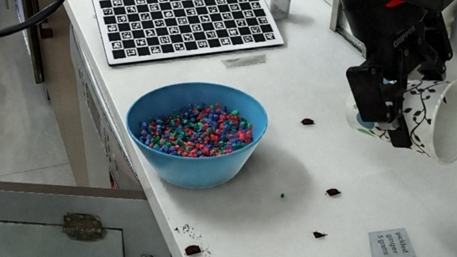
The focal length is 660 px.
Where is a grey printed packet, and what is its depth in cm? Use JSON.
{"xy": [382, 244], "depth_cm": 73.0}
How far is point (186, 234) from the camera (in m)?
0.739
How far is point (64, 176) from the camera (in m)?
2.216
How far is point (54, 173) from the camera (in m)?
2.229
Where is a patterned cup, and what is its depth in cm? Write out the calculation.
Pixel: (426, 120)
Edges: (439, 81), (439, 163)
Apparent size = 163 − 81 = 82 px
Actual size ≈ 8.2 cm
Distance = focal length × actual size ÷ apparent size = 660 × 8.2 ÷ 82 = 66.0 cm
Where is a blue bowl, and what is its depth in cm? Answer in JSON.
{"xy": [189, 173], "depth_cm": 77.0}
